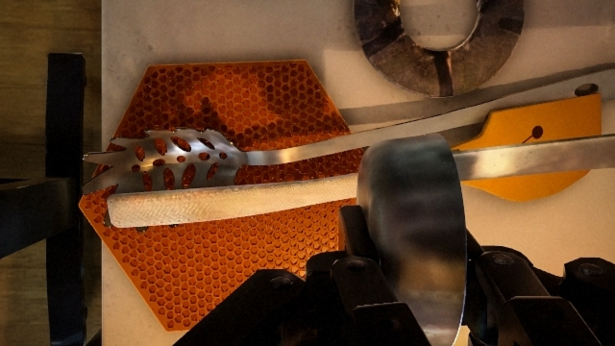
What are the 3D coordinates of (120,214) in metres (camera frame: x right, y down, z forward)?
(-0.104, 0.023, 0.291)

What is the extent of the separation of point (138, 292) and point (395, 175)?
0.794 feet

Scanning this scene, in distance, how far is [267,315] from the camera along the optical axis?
0.353ft

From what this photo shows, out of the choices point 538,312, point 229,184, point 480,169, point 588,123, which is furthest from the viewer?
point 588,123

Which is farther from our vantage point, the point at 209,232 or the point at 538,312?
the point at 209,232

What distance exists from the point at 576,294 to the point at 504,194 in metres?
0.230

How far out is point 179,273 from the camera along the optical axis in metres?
0.335

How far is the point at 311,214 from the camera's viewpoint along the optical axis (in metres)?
0.337

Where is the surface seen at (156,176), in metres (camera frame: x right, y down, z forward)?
(-0.094, 0.002, 0.326)

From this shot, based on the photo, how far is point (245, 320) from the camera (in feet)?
0.345

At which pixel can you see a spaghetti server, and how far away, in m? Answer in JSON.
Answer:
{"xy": [125, 174], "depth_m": 0.318}

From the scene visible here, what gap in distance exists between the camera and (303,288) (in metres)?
0.117

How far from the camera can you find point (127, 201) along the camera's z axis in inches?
11.43

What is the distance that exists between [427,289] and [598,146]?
10.3 centimetres

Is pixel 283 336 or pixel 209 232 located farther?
pixel 209 232

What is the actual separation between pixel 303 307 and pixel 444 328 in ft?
0.151

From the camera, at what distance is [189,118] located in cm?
33.0

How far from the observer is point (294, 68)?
33.0 cm
